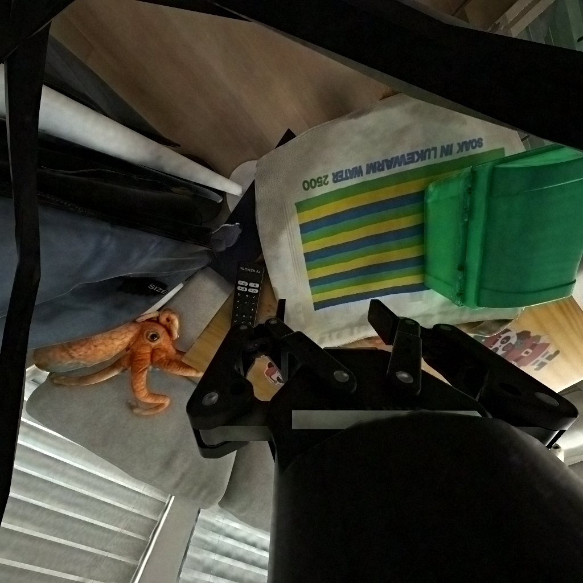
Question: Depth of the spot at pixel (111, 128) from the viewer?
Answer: That's 20.9 centimeters.

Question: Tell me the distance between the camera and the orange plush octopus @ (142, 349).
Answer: About 72.6 centimeters from the camera.

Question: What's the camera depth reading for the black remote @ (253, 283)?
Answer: Somewhere near 25.8 centimeters.

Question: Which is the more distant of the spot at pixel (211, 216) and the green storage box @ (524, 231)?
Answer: That's the spot at pixel (211, 216).

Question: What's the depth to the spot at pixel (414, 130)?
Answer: About 19.6 centimeters from the camera.

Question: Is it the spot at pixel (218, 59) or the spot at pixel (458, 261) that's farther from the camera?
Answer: The spot at pixel (218, 59) sits farther back.

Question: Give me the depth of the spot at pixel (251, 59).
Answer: 85.9 centimeters, roughly.

